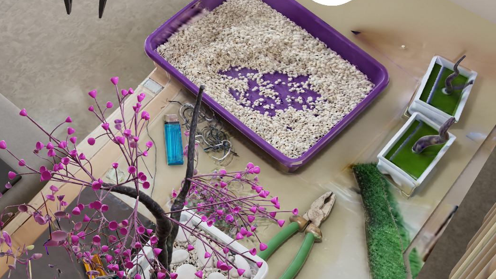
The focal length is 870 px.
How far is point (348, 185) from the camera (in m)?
1.284
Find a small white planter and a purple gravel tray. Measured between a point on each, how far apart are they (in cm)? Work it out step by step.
Small white planter: pixel (414, 151), depth ≈ 126.7 cm
Purple gravel tray: pixel (275, 98), depth ≈ 134.1 cm
Offset across the image ≈ 21.4 cm
Depth offset = 134.1 − 126.7 = 7.4 cm
Straight-line distance = √(offset across the image² + depth offset²) = √(21.4² + 7.4²) = 22.6 cm
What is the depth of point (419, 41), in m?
1.425
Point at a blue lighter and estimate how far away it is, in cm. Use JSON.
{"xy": [172, 127], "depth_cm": 130.4}
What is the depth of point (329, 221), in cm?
125.3
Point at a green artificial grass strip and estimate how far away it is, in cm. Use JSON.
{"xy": [382, 259], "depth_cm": 122.3}
